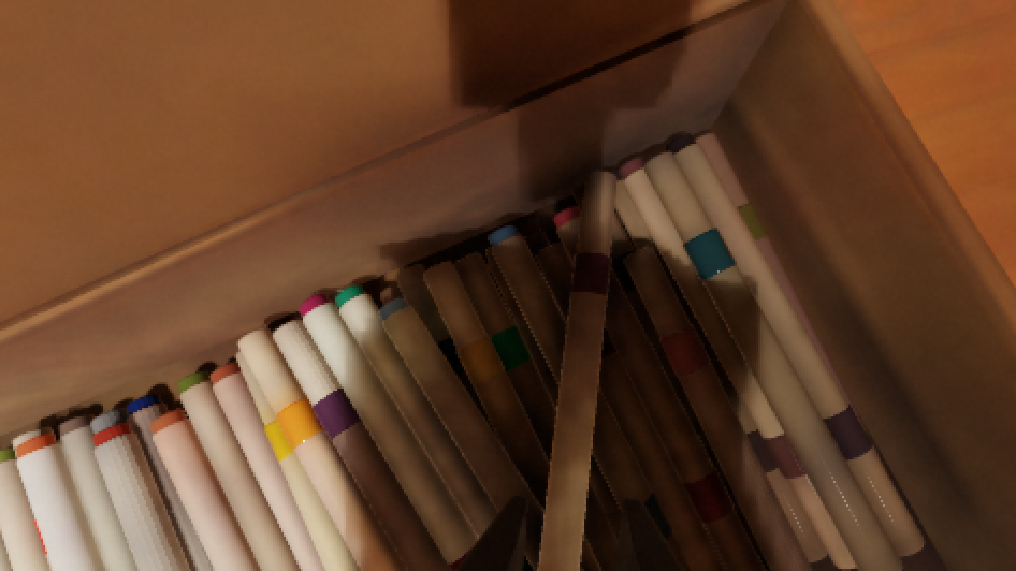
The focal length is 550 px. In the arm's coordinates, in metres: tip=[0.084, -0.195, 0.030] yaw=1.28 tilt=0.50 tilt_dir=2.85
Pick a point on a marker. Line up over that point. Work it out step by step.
Marker: at (565, 481)
Going straight down, the gripper lands at: (573, 475)
Error right in the picture: about -0.003 m
Error up in the picture: about -0.002 m
Picture right, in the arm's axes = (cos(yaw), sin(yaw)) = (cos(1.28), sin(1.28)) = (0.287, 0.958)
Picture up, in the arm's axes = (-sin(yaw), cos(yaw)) = (-0.958, 0.287)
Move = error right * picture right + error up * picture up = -0.003 * (0.287, 0.958) + (-0.002) * (-0.958, 0.287) = (0.001, -0.003) m
New position = tip + move = (0.084, -0.195) + (0.001, -0.003) = (0.085, -0.198) m
Length of the move = sqrt(0.001^2 + (-0.003)^2) = 0.003 m
Lined up before the move (within 0.02 m)? 0.003 < 0.02, so yes
